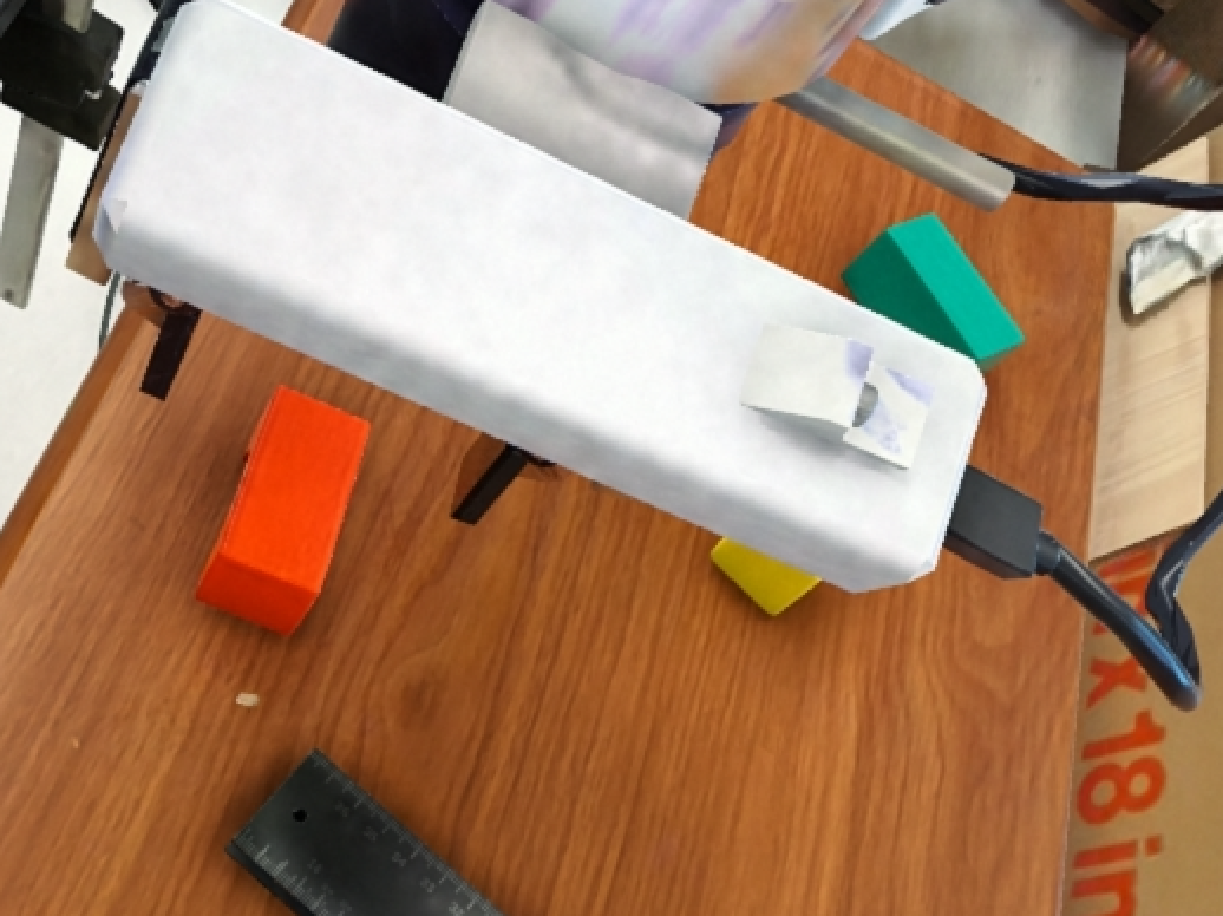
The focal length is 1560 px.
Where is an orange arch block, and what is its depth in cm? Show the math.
Position in the image: (322, 447)
Edges: (247, 620), (325, 404)
Size in the image = √((325 − 247)² + (620 − 404)²) = 230 px
Actual size ≈ 6.5 cm
Depth = focal length × actual size ÷ size in the image = 1560 × 6.5 ÷ 230 = 44.1 cm
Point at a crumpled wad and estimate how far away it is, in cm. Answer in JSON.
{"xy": [1160, 249], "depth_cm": 64.7}
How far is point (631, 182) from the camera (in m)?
0.240
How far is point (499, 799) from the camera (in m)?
0.440
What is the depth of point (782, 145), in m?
0.609
